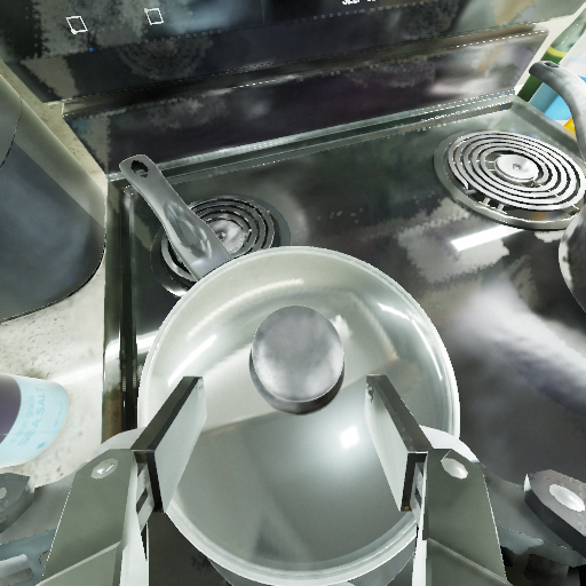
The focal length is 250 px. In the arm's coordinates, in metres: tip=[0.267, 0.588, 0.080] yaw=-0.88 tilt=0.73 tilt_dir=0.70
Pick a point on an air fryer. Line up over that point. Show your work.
Air fryer: at (61, 163)
Spot straight below the gripper: (287, 387)
Gap right in the picture ≈ -0.309 m
Gap up in the picture ≈ 0.296 m
Picture right, in the arm's axes = (cos(yaw), sin(yaw)) = (cos(-0.88), sin(-0.88)) = (0.637, -0.771)
Picture up, in the arm's axes = (-sin(yaw), cos(yaw)) = (0.771, 0.637)
Move = gap right × picture right + gap up × picture up = -0.309 × (0.637, -0.771) + 0.296 × (0.771, 0.637) = (0.031, 0.427) m
Goal = tip + move = (0.267, 0.588) + (0.031, 0.427) = (0.298, 1.015) m
Length of the move = √(0.031² + 0.427²) = 0.428 m
Lined up to begin with (within 0.02 m)? 0.428 ≥ 0.02, so no
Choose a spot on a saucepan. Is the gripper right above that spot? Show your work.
Saucepan: at (189, 234)
Spot straight below the gripper: (287, 387)
Gap right in the picture ≈ -0.085 m
Gap up in the picture ≈ 0.126 m
Picture right, in the arm's axes = (cos(yaw), sin(yaw)) = (cos(-0.88), sin(-0.88)) = (0.637, -0.771)
Picture up, in the arm's axes = (-sin(yaw), cos(yaw)) = (0.771, 0.637)
Move = gap right × picture right + gap up × picture up = -0.085 × (0.637, -0.771) + 0.126 × (0.771, 0.637) = (0.043, 0.146) m
Goal = tip + move = (0.267, 0.588) + (0.043, 0.146) = (0.310, 0.734) m
Length of the move = √(0.043² + 0.146²) = 0.152 m
Lined up (within 0.02 m)? 0.152 ≥ 0.02, so no
